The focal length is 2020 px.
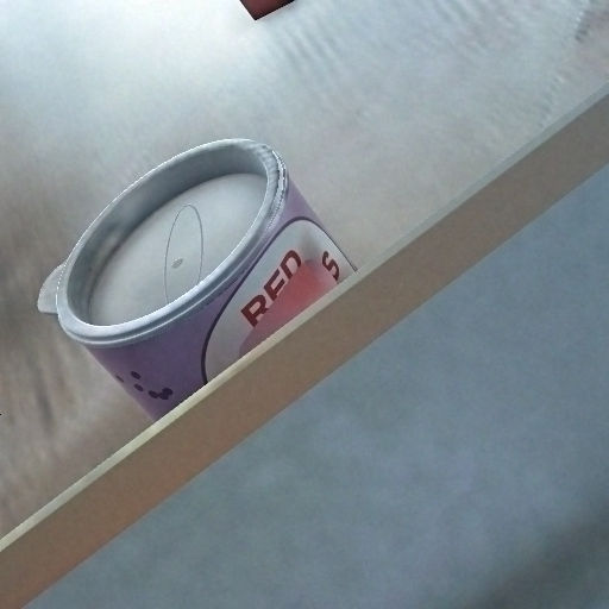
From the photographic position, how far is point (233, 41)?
686 mm

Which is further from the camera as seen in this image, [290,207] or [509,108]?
[509,108]

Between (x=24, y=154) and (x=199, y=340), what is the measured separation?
0.839 feet

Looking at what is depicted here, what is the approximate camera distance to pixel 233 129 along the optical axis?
0.642m

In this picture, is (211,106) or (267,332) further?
(211,106)

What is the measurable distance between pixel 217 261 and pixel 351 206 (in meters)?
0.085

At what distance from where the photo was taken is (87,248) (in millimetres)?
521

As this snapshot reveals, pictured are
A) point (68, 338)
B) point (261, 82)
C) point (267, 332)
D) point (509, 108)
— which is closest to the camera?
point (267, 332)

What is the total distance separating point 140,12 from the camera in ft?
2.447

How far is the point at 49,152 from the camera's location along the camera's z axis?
2.316 feet

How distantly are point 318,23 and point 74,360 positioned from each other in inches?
5.72

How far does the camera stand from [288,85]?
2.106 feet

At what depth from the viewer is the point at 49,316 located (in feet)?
2.046

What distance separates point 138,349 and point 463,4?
0.189 meters

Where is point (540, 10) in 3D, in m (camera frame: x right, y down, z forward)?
(0.069, -0.085, 0.587)

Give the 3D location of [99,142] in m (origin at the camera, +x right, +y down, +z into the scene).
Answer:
(-0.070, -0.055, 0.690)

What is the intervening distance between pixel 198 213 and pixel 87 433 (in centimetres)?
8.3

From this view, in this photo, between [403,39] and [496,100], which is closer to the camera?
[496,100]

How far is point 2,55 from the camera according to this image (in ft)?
2.596

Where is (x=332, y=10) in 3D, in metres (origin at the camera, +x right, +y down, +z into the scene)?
(0.009, -0.096, 0.661)

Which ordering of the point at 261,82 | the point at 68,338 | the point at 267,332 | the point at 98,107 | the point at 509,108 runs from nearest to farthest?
the point at 267,332 → the point at 509,108 → the point at 68,338 → the point at 261,82 → the point at 98,107

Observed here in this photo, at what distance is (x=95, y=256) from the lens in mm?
523

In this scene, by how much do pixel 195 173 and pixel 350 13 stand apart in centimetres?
14.7
